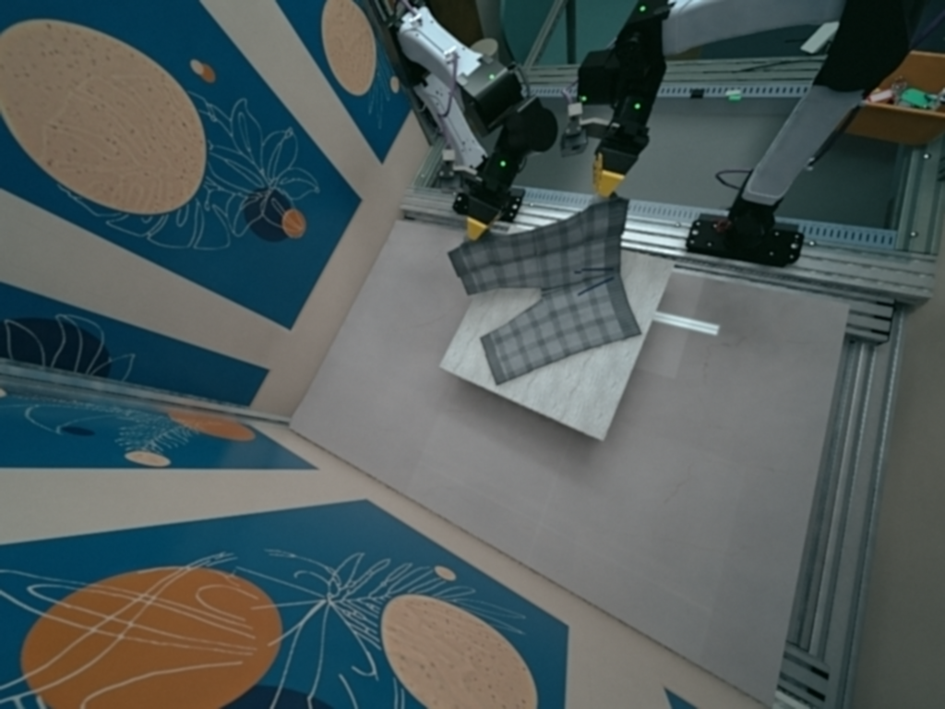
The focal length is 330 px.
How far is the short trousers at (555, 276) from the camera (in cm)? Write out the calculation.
True size ≈ 24.9 cm
Opposite edges: (538, 227), (582, 351)
Size in pixels = √((582 − 538)² + (351 − 227)²) = 132 px
Depth = focal length × true size / size in pixels = 330 × 24.9 / 132 = 62.2 cm
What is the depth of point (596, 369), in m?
0.630
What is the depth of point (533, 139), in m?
0.496
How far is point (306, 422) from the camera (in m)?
0.907
